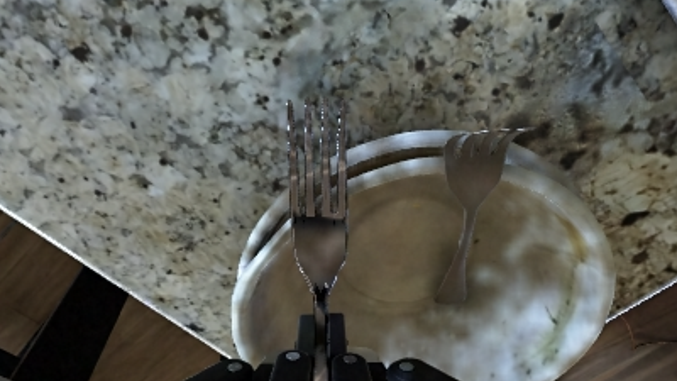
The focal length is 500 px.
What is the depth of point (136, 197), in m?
0.316
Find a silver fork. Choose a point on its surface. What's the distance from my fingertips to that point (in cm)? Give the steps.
Where the fingertips would meet: pixel (321, 336), depth ≈ 21.4 cm
Silver fork: pixel (322, 244), depth ≈ 20.3 cm
Forward = object depth - fingertip depth = 20.3 - 21.4 = -1.1 cm
Right of the fingertips ≈ 0.1 cm
Down from the fingertips ≈ -3.9 cm
Total distance = √(forward² + right² + down²) = √((-1.1)² + 0.1² + (-3.9)²) = 4.1 cm
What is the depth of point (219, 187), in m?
0.313
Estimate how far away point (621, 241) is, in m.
0.342
